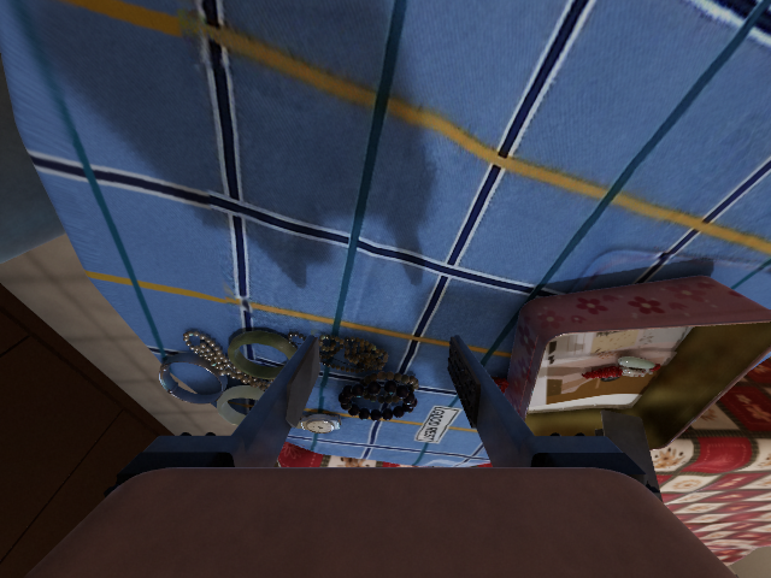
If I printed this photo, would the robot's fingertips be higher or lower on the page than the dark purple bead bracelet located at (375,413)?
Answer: Higher
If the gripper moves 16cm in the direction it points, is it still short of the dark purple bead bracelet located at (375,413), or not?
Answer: No
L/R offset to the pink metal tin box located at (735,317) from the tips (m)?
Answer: Right by 0.236m
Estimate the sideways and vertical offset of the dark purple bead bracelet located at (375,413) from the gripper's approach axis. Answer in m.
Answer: Left by 0.012m and down by 0.146m
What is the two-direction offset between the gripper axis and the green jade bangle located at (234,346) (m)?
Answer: Left by 0.136m and down by 0.028m
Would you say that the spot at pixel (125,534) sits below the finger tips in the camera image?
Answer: Yes
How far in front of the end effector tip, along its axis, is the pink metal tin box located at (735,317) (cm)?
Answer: ~1.3cm
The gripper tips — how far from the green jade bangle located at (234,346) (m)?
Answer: ~0.153m
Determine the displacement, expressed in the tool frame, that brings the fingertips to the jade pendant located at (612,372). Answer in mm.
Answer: Right by 231mm, down by 67mm and forward by 82mm
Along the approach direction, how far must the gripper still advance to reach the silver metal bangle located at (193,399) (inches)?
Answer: ~4.1in
